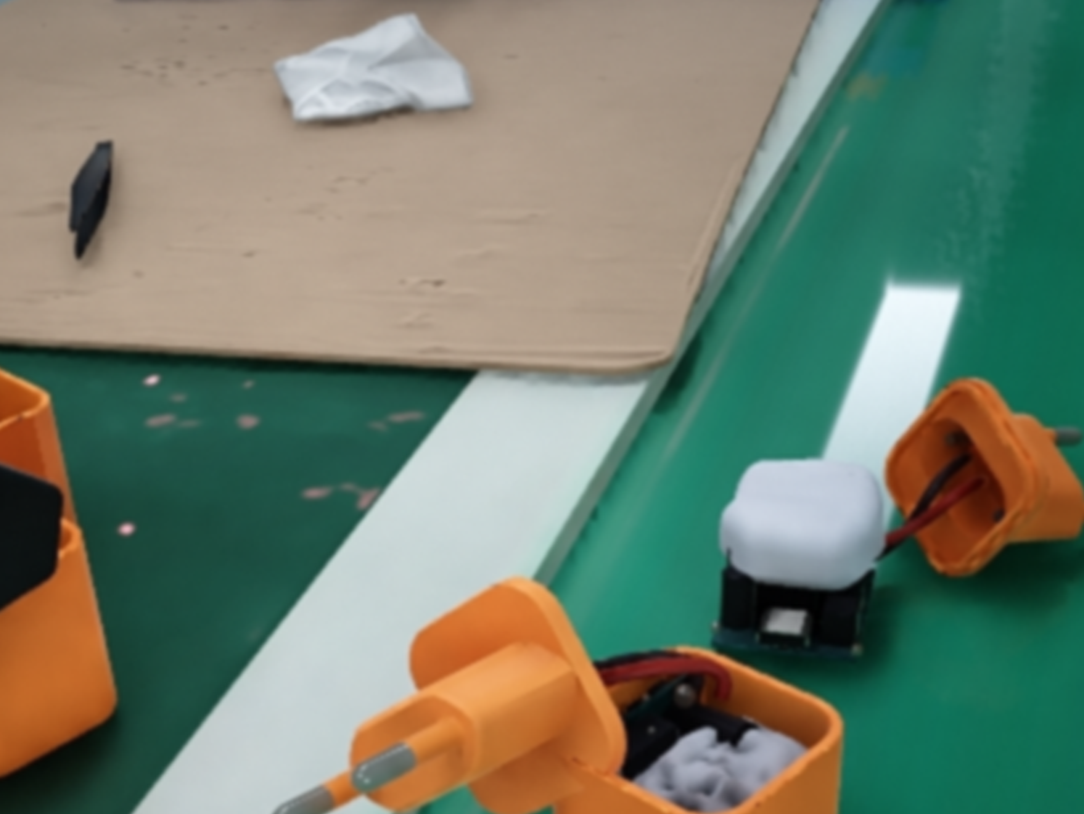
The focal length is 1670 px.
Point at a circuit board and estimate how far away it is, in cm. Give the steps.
Position in the image: (807, 548)
Opposite edges: (837, 660), (858, 465)
Size in the image = sqrt((858 - 837)^2 + (660 - 465)^2) = 196 px
Real size: about 3.5 cm
Depth = focal length * real size / size in the image = 1670 * 3.5 / 196 = 29.8 cm
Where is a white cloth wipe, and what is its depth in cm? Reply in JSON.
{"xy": [408, 67], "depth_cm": 57.0}
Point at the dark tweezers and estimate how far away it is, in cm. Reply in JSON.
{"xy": [83, 188], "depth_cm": 50.1}
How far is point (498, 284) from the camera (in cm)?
43.0
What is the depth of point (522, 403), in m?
0.379
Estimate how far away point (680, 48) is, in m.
0.597
